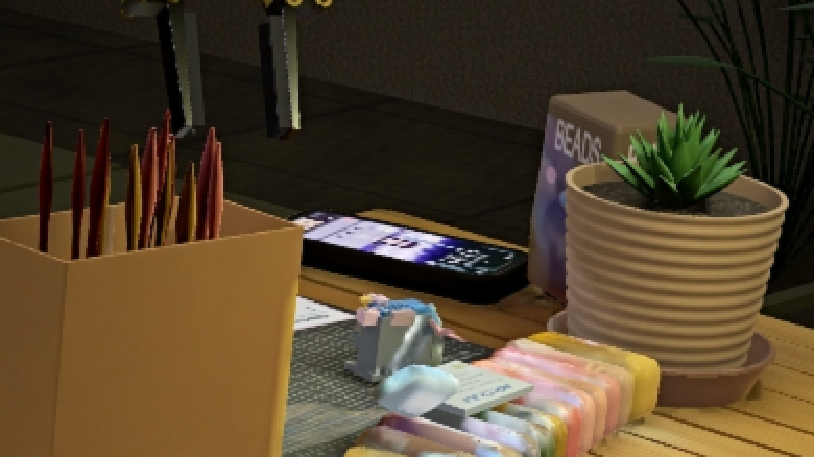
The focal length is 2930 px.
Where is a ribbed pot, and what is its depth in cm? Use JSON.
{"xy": [706, 257], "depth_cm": 159.2}
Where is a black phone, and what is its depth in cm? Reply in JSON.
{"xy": [476, 272], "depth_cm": 179.1}
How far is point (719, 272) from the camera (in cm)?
159.8
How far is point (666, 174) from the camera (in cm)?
161.8
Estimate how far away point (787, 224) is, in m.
3.07
